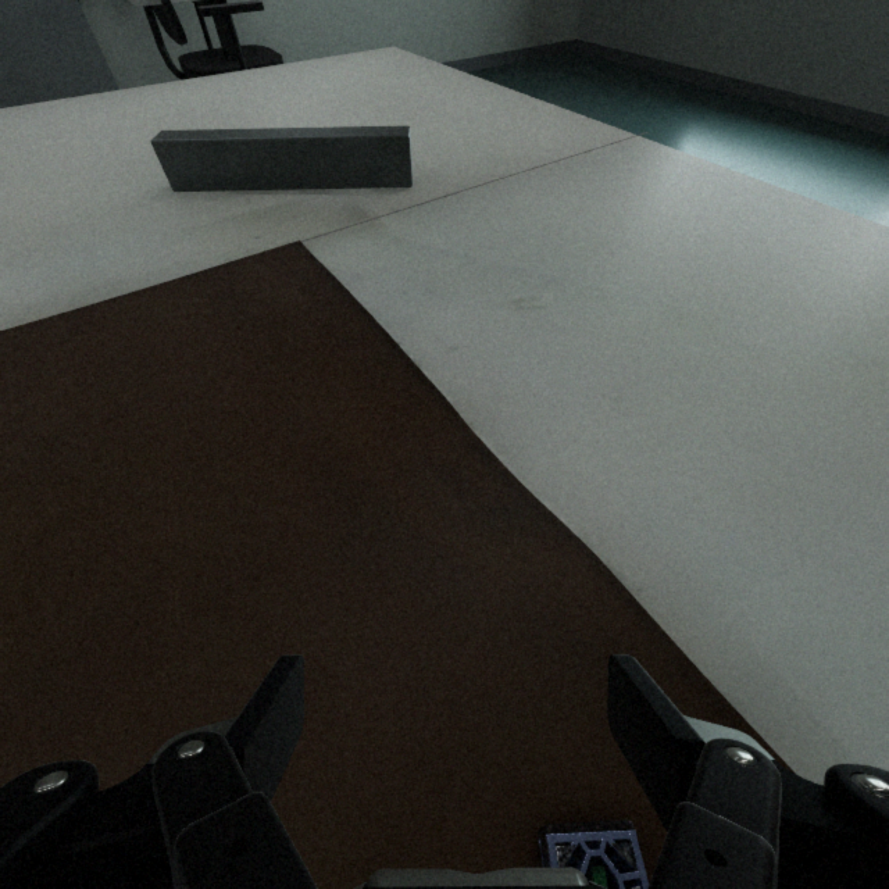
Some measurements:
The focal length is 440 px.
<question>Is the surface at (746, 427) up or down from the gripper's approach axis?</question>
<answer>up</answer>
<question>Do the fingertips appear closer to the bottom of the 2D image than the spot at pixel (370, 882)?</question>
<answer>no</answer>
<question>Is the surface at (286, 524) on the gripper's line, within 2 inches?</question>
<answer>no</answer>
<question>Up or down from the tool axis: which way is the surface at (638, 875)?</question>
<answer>down</answer>
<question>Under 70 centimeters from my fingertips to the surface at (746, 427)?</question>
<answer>yes</answer>
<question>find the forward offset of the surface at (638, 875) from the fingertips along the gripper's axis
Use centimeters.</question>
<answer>about 2.2 centimeters</answer>
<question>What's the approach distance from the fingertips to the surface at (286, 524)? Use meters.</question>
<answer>about 0.144 meters</answer>
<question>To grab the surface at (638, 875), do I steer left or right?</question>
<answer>right</answer>
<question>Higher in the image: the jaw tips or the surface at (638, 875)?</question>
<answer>the jaw tips</answer>
